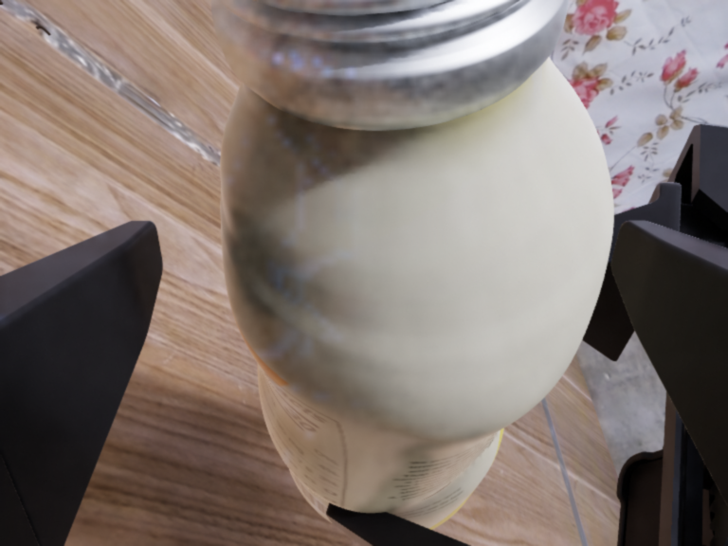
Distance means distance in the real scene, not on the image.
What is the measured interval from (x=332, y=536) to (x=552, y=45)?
1.054ft

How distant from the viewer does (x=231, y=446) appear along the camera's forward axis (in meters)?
0.302

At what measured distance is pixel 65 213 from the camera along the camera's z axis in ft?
0.932

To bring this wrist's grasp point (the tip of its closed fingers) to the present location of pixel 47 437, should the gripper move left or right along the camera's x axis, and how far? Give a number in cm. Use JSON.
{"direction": "left", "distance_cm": 4.5}

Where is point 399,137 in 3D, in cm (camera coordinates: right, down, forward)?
(0.4, -1.4, 6.3)

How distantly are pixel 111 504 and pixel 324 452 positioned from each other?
16.9cm

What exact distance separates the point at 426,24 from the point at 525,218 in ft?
0.092

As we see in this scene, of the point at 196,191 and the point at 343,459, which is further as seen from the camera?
the point at 196,191

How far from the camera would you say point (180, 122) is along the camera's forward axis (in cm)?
39.1

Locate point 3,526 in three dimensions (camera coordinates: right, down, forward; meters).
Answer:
(-0.041, 0.029, 0.068)

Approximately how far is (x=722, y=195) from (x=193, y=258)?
0.269 m

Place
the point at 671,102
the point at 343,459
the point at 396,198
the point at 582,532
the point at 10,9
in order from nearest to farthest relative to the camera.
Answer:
1. the point at 396,198
2. the point at 343,459
3. the point at 10,9
4. the point at 582,532
5. the point at 671,102

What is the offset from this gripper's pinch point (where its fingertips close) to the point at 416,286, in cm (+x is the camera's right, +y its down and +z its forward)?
(0.1, 0.6, -4.1)

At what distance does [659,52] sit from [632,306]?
2.364 feet

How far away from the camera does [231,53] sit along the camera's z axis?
63 millimetres

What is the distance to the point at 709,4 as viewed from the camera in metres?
0.663

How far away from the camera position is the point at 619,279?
0.112m

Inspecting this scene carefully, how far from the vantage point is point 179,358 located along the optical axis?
30.1 centimetres

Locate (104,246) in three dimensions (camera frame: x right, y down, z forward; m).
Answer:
(-0.040, -0.004, 0.091)

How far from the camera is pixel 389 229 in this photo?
0.068 metres

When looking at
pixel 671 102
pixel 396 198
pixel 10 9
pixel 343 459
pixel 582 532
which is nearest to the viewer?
pixel 396 198

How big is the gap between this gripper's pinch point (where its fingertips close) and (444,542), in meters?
0.066

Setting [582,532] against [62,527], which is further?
[582,532]

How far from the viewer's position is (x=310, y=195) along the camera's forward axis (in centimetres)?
7.0

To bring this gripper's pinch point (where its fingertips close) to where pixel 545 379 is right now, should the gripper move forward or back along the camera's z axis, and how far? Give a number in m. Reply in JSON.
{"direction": "back", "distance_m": 0.030}

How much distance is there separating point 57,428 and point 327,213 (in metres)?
0.046
